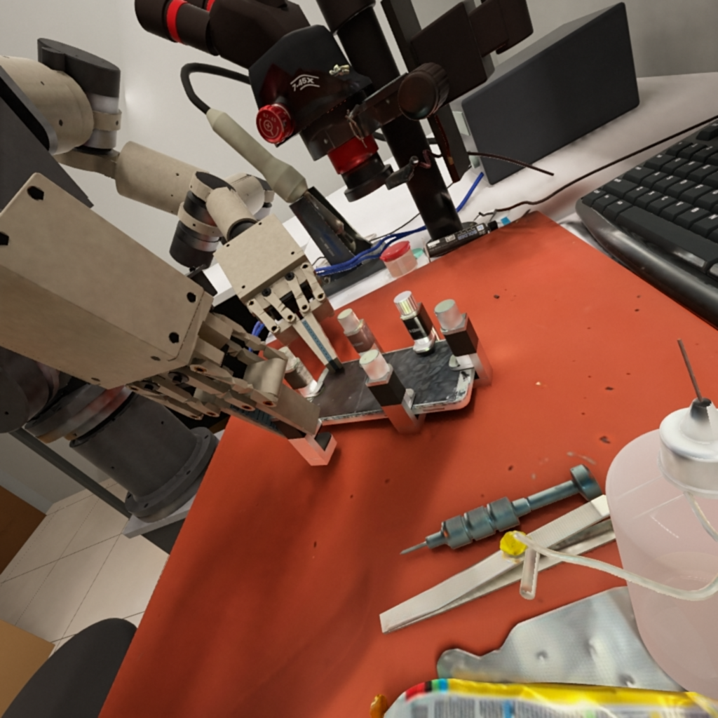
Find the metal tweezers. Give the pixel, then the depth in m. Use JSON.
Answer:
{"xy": [493, 571], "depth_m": 0.179}

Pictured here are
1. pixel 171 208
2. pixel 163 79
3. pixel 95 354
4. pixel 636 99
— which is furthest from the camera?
pixel 163 79

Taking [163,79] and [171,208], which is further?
[163,79]

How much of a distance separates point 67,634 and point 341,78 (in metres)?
2.11

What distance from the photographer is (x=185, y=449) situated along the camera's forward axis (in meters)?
0.50

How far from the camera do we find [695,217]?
28.3 centimetres

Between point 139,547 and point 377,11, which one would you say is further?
point 139,547

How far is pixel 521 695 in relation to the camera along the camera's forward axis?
14.4 cm

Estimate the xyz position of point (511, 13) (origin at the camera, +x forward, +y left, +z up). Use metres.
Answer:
(0.325, -0.125, 0.284)

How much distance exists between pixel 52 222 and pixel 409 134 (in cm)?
41.3

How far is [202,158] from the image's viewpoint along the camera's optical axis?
58.64 inches

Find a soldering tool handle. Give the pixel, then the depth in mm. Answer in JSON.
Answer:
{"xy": [273, 174], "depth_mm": 556}

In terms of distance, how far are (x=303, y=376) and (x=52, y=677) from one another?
840 mm

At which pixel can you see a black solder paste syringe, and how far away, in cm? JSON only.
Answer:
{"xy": [469, 235], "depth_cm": 48.9}

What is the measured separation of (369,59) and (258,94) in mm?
124

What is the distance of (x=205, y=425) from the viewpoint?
2.04 metres

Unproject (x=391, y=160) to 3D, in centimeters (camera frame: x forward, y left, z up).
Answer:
(141.4, -11.7, 71.1)

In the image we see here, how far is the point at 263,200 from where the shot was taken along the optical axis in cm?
69.4

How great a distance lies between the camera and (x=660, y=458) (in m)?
0.09

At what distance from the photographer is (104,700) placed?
62.0cm
